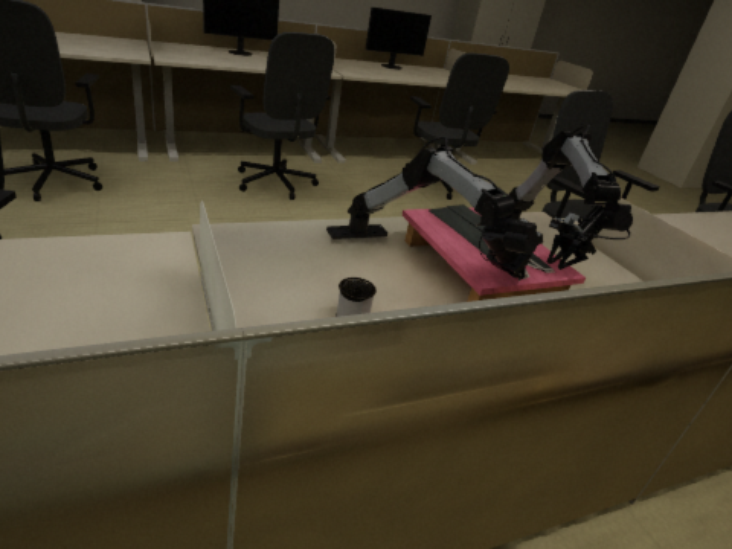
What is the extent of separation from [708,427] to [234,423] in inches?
64.55

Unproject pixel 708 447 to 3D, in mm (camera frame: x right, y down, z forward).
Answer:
(1221, 619, 1805)

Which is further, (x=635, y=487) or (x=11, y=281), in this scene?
(x=635, y=487)

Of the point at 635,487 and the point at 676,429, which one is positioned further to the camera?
the point at 635,487

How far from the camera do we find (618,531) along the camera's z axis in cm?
173.3

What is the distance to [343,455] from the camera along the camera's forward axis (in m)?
0.997

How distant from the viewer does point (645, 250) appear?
5.558 feet

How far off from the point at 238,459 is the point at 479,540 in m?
0.955

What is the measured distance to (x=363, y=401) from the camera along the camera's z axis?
92.8 cm

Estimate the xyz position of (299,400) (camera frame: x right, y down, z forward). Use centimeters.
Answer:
(-11.6, 21.9, 85.9)

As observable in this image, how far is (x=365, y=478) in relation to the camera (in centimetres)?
107.2

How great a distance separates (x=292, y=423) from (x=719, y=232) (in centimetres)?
232.7

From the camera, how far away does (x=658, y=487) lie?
1839 millimetres

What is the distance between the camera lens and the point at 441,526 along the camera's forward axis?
52.94 inches

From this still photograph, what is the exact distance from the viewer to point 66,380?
66.2cm

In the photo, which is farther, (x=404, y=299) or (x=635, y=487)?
(x=635, y=487)

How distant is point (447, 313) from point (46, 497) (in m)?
0.710

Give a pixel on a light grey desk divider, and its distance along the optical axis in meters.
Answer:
[215,290], 1.067 meters
